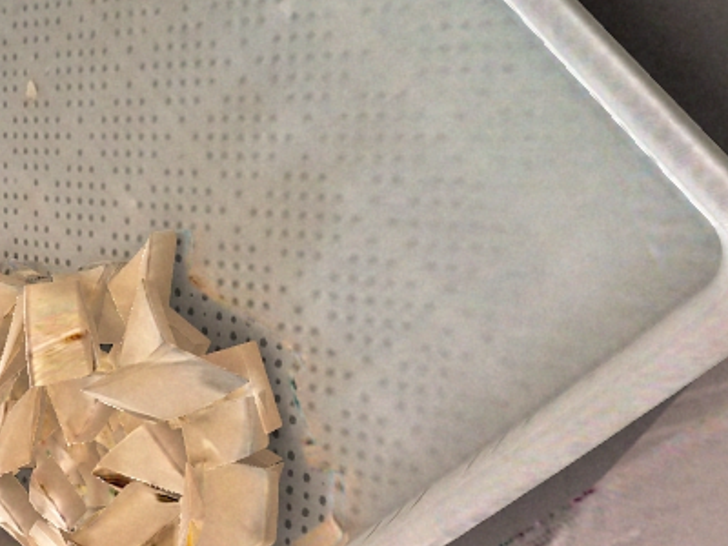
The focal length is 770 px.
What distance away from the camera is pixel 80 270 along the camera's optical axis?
433 millimetres

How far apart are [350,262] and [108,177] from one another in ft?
0.53

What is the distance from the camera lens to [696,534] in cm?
32.5

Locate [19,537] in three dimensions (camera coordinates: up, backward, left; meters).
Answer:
(-0.170, -0.474, 0.221)

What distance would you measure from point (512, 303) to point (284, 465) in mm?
147

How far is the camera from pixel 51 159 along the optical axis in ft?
1.47

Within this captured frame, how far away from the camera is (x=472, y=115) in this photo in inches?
13.37

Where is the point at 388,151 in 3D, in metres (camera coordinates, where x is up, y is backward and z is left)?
(0.055, -0.357, -0.010)

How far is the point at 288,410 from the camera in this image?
0.39 meters

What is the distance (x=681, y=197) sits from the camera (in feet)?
1.01

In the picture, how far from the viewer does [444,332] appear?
0.35 metres

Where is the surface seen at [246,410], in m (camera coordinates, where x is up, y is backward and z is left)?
(-0.068, -0.379, 0.059)

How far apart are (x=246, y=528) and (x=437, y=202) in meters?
0.18

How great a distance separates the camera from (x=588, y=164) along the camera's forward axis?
1.056 ft

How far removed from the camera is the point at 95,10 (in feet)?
1.39
